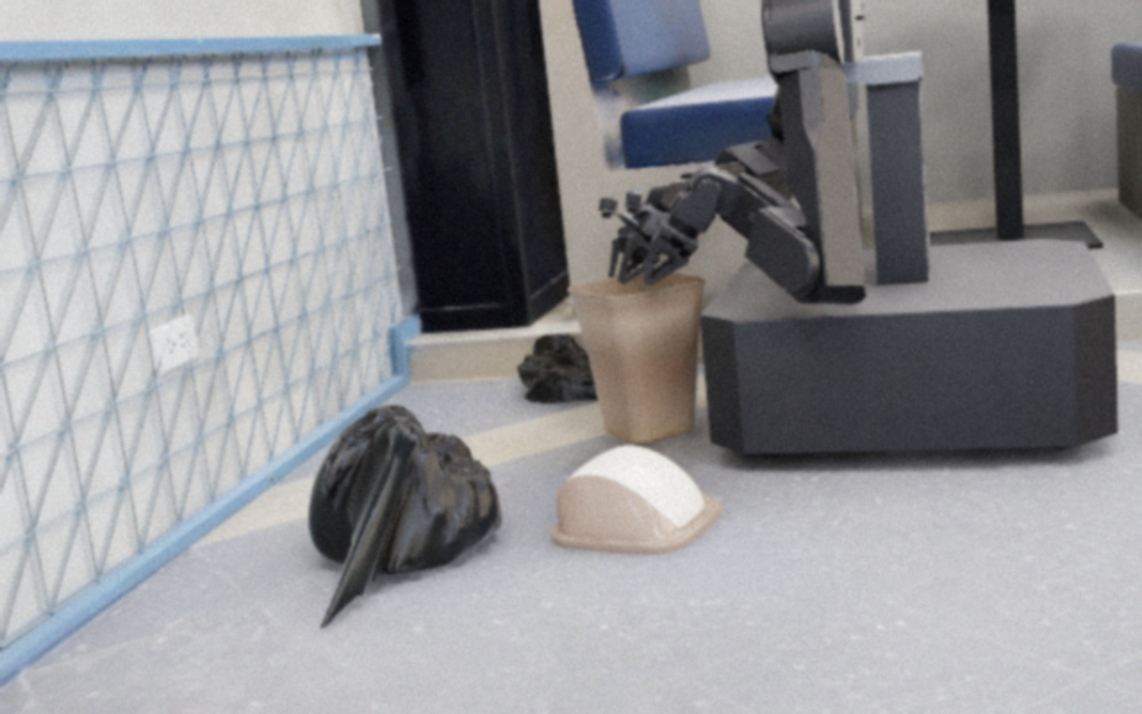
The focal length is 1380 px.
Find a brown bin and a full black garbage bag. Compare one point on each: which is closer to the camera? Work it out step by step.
Brown bin: pixel (636, 323), depth ≈ 227.8 cm
Full black garbage bag: pixel (402, 479), depth ≈ 183.0 cm
Compare the depths: 183.0 < 227.8
Closer to the camera: full black garbage bag
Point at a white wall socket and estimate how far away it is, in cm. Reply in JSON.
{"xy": [179, 352], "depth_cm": 212.7}
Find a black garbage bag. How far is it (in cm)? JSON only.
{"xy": [573, 379], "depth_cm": 268.8}
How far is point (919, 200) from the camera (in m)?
2.188
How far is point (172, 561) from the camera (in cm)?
202.1
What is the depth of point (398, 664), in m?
1.583
